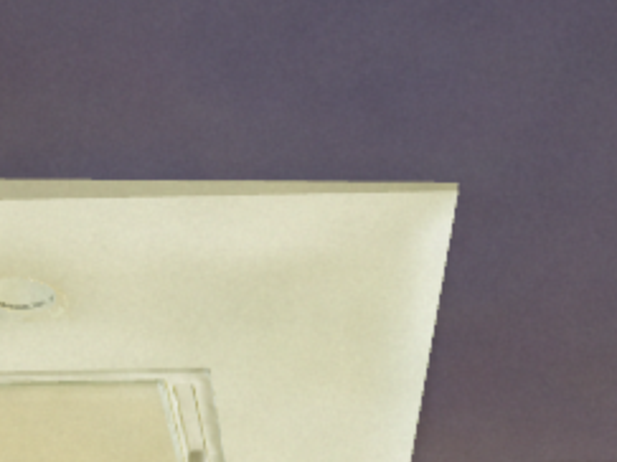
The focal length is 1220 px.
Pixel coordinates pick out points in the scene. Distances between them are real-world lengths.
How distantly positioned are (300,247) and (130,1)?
1.21 inches

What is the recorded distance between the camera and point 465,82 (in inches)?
3.68

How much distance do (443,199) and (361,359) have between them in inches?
1.10

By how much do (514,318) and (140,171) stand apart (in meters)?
0.044

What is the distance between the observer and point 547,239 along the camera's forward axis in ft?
0.371

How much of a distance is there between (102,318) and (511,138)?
44 mm

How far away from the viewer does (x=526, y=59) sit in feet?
0.299

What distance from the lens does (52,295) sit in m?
0.115

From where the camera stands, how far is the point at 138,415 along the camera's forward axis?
5.32 inches

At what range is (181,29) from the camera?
8.9 centimetres

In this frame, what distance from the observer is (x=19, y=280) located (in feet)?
0.371

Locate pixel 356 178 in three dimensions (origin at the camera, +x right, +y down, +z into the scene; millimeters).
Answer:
(4, -4, 105)

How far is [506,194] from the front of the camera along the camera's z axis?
4.20 inches

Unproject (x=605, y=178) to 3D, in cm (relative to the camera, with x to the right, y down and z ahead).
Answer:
(2.5, -0.4, 10.4)

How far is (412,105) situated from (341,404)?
50 mm

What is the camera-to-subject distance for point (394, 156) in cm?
10.2

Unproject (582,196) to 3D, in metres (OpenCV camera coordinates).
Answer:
(0.024, -0.003, 0.107)
